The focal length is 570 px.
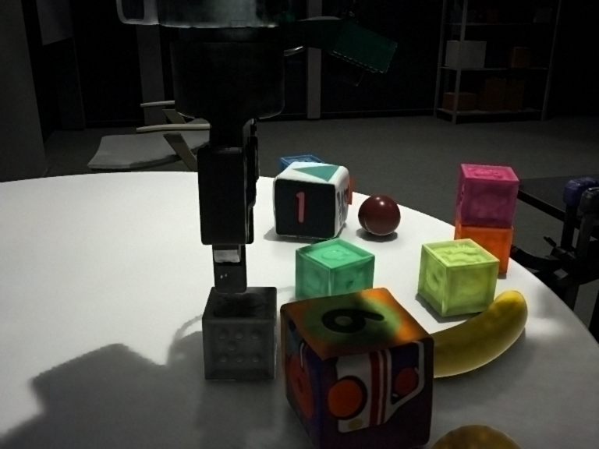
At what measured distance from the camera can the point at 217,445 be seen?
0.372m

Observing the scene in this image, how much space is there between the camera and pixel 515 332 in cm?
46.5

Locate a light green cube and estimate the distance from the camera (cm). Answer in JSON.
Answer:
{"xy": [442, 269], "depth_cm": 52.5}

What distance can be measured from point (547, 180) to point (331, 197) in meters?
0.424

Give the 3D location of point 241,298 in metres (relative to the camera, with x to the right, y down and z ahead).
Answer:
(-0.046, 0.058, 0.449)

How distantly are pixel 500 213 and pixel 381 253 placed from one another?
0.142m

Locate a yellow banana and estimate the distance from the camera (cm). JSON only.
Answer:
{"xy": [508, 310], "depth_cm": 47.3}

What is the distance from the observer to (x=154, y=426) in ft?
1.275

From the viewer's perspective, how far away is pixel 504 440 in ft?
0.989

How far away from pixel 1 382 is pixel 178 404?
0.143 metres

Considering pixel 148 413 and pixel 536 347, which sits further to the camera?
pixel 536 347

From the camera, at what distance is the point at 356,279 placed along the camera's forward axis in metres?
0.532

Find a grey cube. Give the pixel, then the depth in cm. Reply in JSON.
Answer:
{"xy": [242, 320], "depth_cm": 41.9}

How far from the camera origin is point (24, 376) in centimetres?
44.2

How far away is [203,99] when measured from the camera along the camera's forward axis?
1.153 feet

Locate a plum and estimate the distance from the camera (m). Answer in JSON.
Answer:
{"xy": [375, 207], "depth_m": 0.697}

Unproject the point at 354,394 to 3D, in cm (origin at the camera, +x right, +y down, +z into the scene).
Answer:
(3.2, 10.0, 33.2)

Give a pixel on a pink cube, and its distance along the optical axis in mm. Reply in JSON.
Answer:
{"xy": [478, 183], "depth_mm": 590}

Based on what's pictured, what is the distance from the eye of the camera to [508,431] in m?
0.385

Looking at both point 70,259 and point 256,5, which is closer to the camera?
point 256,5

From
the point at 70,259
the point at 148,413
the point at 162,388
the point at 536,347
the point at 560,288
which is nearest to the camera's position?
the point at 148,413

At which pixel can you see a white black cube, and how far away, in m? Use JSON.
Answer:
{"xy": [320, 211], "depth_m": 0.684}

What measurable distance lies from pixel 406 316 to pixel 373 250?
1.010 ft
